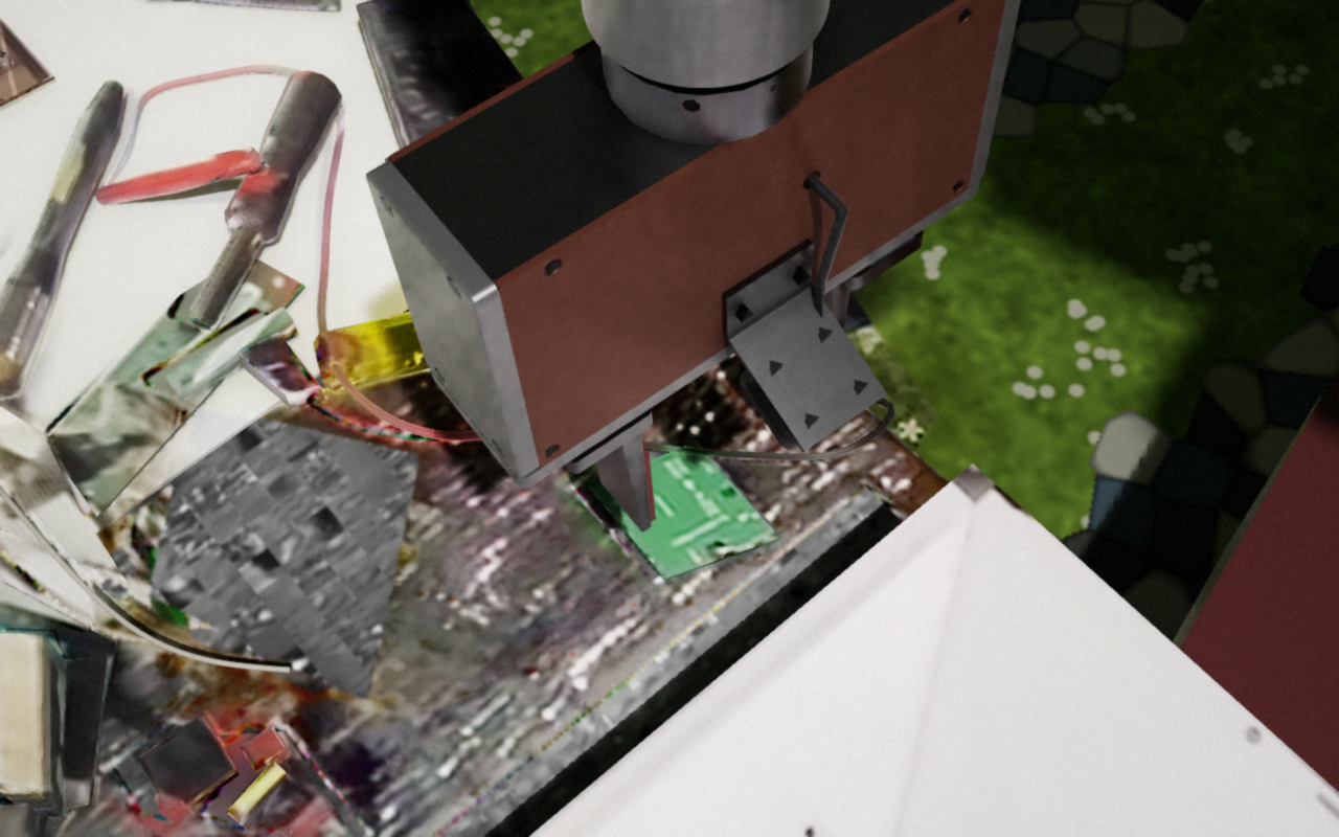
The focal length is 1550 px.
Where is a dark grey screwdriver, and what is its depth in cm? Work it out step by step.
Pixel: (281, 173)
Opposite edges: (237, 189), (287, 213)
Apparent span = √((287 - 237)² + (213 - 189)²) = 55 px
Actual span ≈ 2.1 cm
Depth = focal length × actual span / apparent span = 1550 × 2.1 / 55 = 59.2 cm
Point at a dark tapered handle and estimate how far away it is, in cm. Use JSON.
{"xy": [18, 323], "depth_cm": 58.6}
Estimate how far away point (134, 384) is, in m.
0.587
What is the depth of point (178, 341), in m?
0.596
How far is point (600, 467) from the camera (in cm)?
46.9
